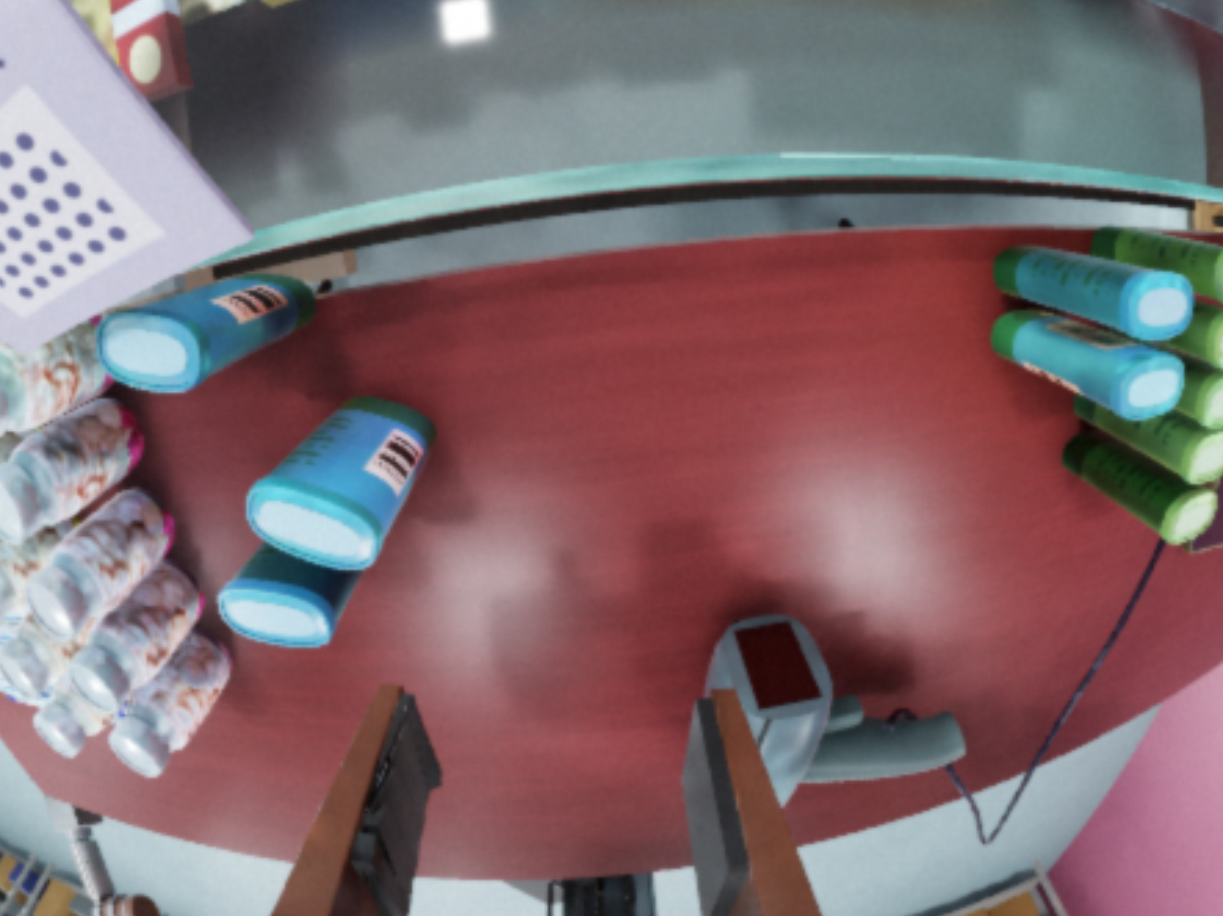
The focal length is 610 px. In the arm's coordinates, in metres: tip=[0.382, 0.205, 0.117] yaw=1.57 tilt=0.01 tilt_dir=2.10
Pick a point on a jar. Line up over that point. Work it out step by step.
Jar: pixel (109, 430)
Where the gripper would land: (568, 458)
Gap right in the picture ≈ -0.191 m
Gap up in the picture ≈ 0.018 m
Picture right, in the arm's axes = (cos(yaw), sin(yaw)) = (cos(1.57), sin(1.57)) = (0.001, 1.000)
Picture up, in the arm's axes = (-sin(yaw), cos(yaw)) = (-1.000, 0.001)
Move = gap right · picture right + gap up · picture up = -0.191 · (0.001, 1.000) + 0.018 · (-1.000, 0.001) = (-0.018, -0.191) m
New position = tip + move = (0.382, 0.205) + (-0.018, -0.191) = (0.364, 0.014) m
Distance to move = √((-0.018)² + (-0.191)²) = 0.192 m
Lined up before the move (within 0.02 m)? 0.192 ≥ 0.02, so no
